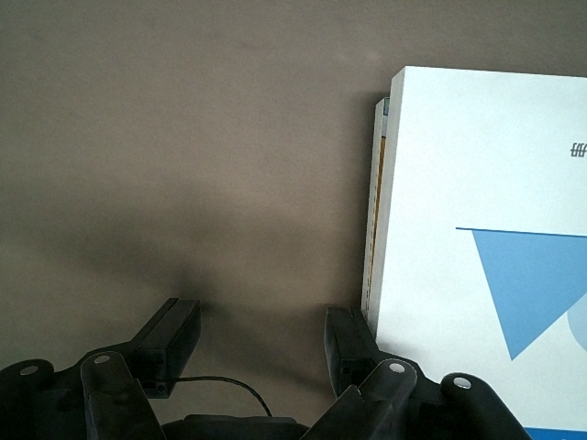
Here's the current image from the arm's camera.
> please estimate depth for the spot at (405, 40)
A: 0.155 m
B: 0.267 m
A
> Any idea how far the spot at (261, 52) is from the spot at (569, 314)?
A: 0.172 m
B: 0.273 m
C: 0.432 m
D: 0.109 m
A
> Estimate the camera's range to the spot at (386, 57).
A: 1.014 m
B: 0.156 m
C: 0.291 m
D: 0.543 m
B
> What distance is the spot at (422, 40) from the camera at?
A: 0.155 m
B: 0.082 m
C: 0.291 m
A
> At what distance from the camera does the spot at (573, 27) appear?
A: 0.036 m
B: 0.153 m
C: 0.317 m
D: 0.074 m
B
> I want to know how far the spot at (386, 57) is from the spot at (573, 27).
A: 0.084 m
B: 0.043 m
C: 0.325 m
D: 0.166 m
A
